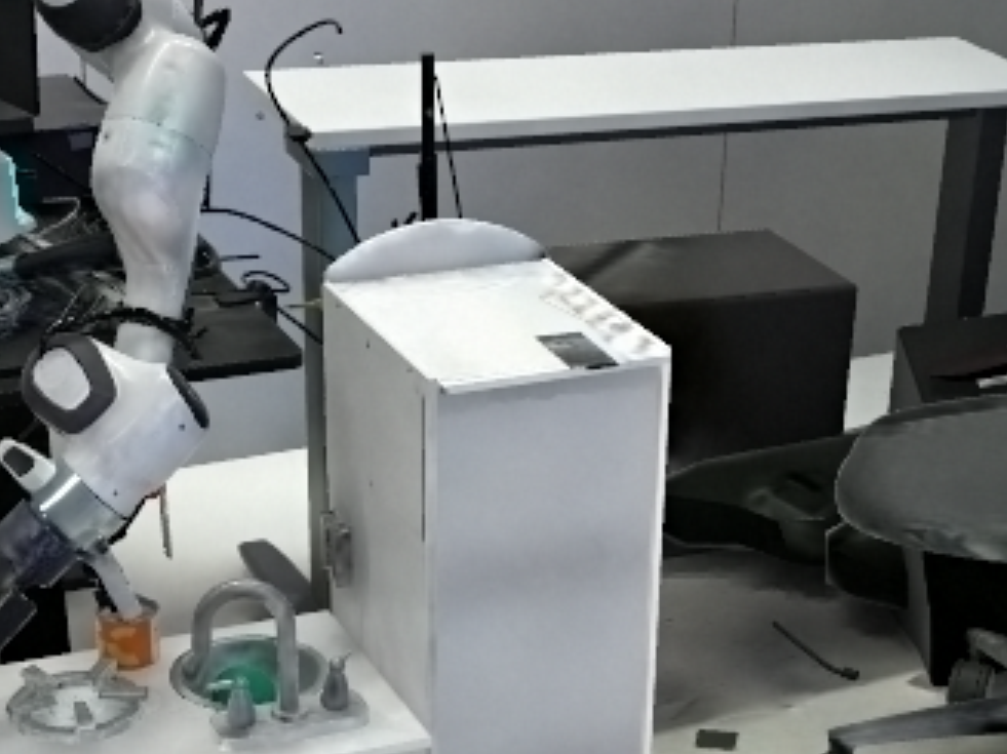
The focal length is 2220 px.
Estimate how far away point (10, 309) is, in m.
2.421
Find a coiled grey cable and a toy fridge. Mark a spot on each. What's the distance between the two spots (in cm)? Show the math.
Coiled grey cable: at (7, 318), depth ≈ 241.6 cm
Toy fridge: at (457, 244), depth ≈ 233.0 cm
Offset across the image ≈ 50.1 cm
Depth offset = 241.6 - 233.0 = 8.6 cm
Total distance = √(offset across the image² + depth offset²) = √(50.1² + 8.6²) = 50.8 cm
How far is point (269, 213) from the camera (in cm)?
376.5
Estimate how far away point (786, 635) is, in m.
3.455
